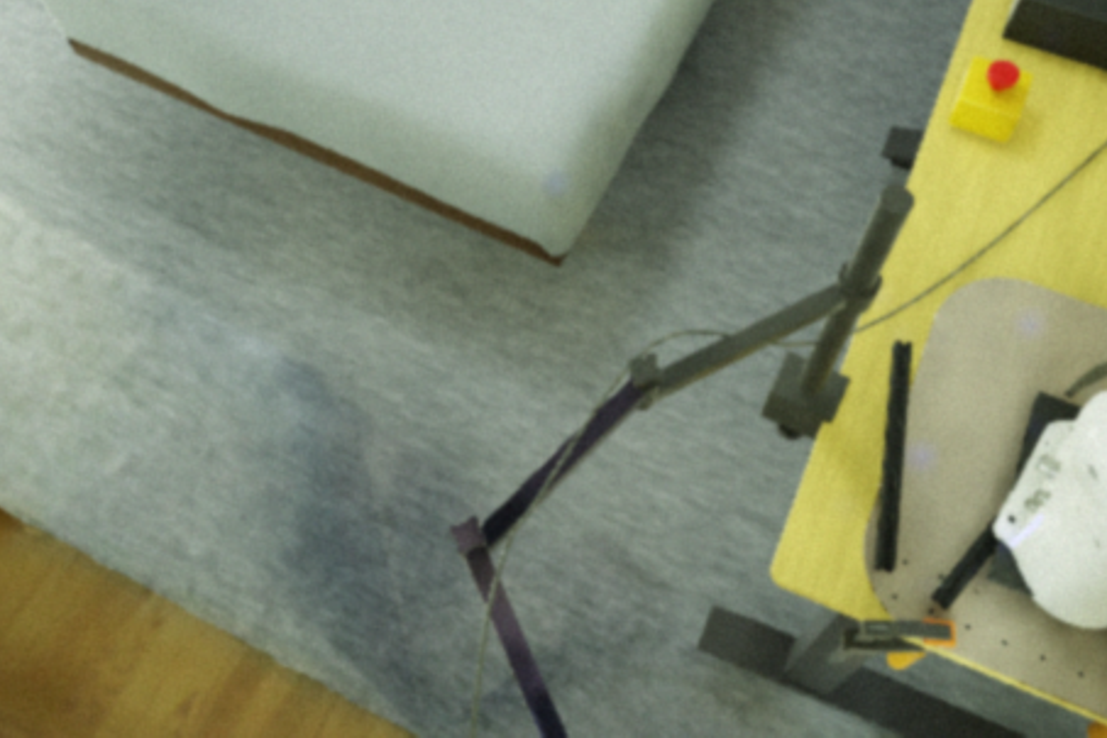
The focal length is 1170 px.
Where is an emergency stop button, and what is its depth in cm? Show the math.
Position in the image: (988, 116)
Opposite edges: (979, 134), (1003, 61)
Size in the image = sqrt((1003 - 979)^2 + (134 - 61)^2) = 77 px
Real size: about 9.9 cm
Distance from the camera = focal length * real size / size in the image = 1170 * 9.9 / 77 = 150.4 cm
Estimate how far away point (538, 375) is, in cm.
223.6
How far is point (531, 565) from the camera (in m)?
2.068
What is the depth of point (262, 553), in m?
2.081
